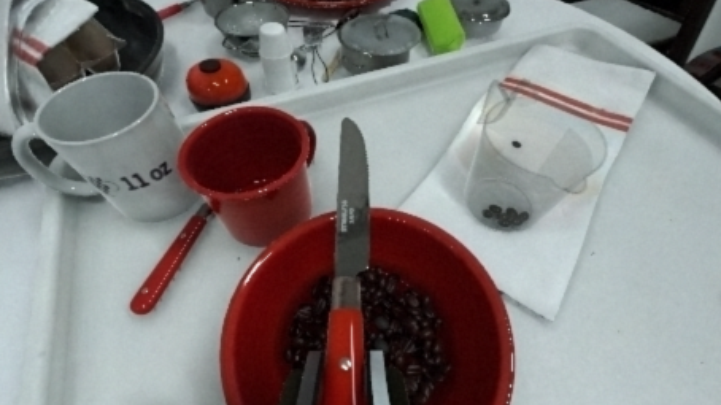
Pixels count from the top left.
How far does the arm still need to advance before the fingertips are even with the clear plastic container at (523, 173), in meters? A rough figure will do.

Roughly 0.10 m

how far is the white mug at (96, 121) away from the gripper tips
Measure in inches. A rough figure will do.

Roughly 11 in

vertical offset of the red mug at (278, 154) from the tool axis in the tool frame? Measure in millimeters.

63 mm up

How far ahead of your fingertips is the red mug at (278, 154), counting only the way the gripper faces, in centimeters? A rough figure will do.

Roughly 19 cm

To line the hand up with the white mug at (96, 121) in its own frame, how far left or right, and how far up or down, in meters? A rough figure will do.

0.21 m to the left, 0.09 m up

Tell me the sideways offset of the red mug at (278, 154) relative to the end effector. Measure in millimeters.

65 mm to the left

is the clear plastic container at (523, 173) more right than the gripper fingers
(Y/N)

Y

